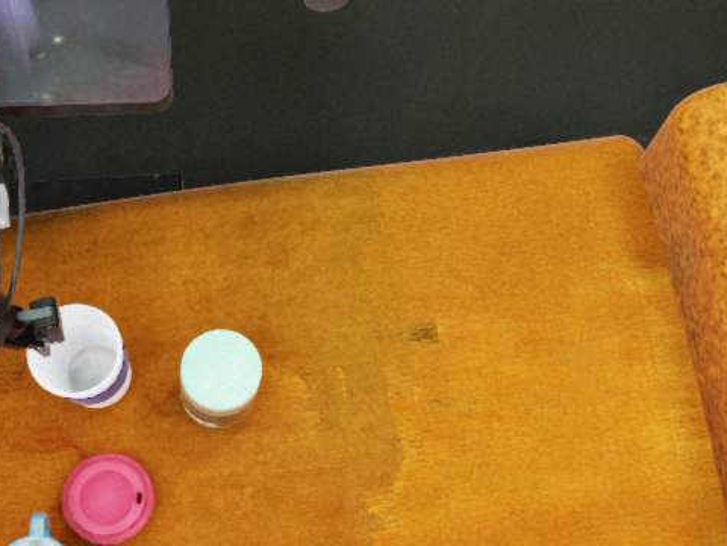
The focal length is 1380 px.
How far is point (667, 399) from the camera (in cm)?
156.0
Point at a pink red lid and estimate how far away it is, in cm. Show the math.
Location: (97, 508)
Opposite edges: (62, 498), (154, 498)
Size in the image = 154 - 62 = 92 px
Physical size ≈ 9.5 cm
Distance from the camera = focal length · physical size / size in the image = 1380 · 9.5 / 92 = 142.5 cm
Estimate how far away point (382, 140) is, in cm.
212.1
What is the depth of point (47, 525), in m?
1.420
